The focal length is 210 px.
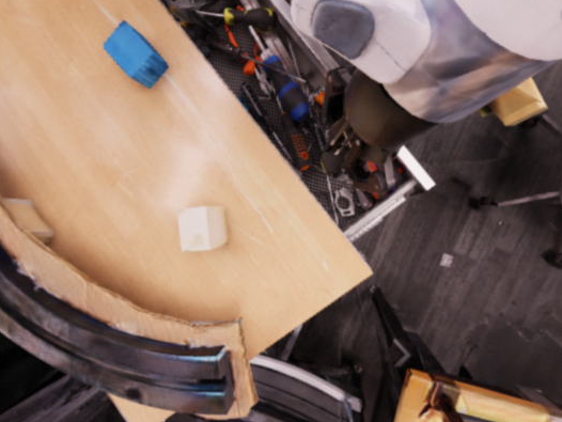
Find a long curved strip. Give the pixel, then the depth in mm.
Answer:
[153, 360], 242 mm

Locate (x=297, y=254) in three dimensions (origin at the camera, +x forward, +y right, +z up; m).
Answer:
(0.282, 0.027, -0.061)

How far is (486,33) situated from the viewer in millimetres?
77

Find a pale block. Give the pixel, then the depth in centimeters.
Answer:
(191, 221), 27.0 centimeters

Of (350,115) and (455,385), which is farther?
(455,385)

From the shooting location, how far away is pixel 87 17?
36.9 cm

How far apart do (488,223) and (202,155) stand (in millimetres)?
1295

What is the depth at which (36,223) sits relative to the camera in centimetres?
37.2

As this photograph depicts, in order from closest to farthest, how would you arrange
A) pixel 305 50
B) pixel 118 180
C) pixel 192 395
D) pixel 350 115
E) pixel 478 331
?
pixel 350 115
pixel 192 395
pixel 118 180
pixel 305 50
pixel 478 331

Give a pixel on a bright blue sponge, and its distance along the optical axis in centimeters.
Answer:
[145,61], 31.0 centimeters

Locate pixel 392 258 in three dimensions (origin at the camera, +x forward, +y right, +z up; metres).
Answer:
(1.038, 0.601, -0.250)

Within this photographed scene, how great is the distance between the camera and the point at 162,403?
238 millimetres

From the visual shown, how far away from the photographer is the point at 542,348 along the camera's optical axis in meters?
0.852

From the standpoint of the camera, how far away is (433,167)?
1003 millimetres

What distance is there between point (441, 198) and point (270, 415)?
44.35 inches

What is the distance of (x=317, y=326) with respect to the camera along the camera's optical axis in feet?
3.699

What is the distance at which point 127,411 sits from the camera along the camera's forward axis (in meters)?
0.346

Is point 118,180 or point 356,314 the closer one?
point 118,180

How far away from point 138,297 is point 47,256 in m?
0.119

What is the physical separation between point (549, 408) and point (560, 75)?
1.368m
